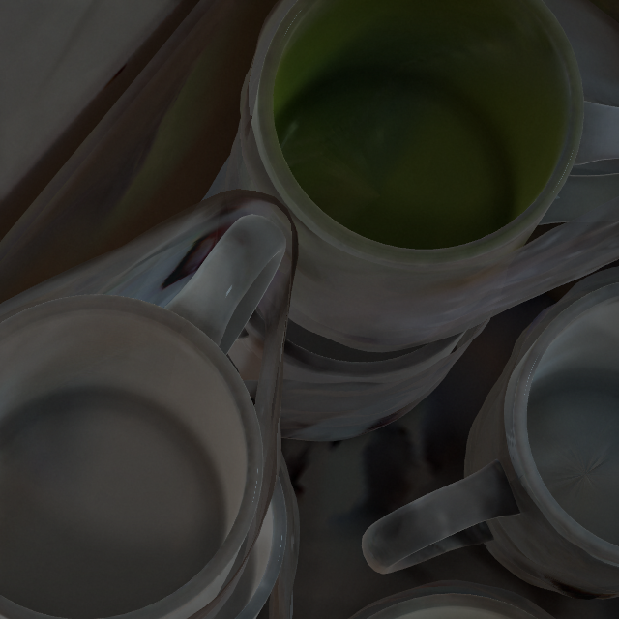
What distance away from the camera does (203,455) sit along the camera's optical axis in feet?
1.943

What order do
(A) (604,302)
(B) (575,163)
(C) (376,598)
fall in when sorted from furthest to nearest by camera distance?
(C) (376,598), (A) (604,302), (B) (575,163)

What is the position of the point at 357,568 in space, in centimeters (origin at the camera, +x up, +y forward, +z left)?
(-8.2, 70.5, -1.5)

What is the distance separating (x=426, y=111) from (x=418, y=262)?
11.2cm

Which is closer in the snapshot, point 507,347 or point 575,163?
point 575,163

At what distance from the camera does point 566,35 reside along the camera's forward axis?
54.5 cm

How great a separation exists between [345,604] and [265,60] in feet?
0.743

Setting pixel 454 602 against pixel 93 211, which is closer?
pixel 93 211

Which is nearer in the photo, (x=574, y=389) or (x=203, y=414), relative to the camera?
(x=203, y=414)

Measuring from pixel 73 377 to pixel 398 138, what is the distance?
0.122m

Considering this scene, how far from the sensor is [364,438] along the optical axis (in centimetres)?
71.4

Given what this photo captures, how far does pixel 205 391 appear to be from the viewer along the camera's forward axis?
0.537m

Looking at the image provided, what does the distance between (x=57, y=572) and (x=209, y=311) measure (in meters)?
0.107

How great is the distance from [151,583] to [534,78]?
0.167 meters

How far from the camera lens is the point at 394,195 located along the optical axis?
0.627m

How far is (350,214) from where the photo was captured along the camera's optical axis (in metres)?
0.625

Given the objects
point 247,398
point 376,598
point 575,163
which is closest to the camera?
point 247,398

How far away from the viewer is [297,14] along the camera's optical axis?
21.25 inches

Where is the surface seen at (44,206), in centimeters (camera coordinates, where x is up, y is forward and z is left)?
(2.4, 51.8, 6.2)

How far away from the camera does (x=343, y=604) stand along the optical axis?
0.702 meters

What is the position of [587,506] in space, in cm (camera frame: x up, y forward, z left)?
(-6.3, 70.8, -8.9)

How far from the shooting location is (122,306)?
19.79 inches

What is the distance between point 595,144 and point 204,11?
0.339 feet
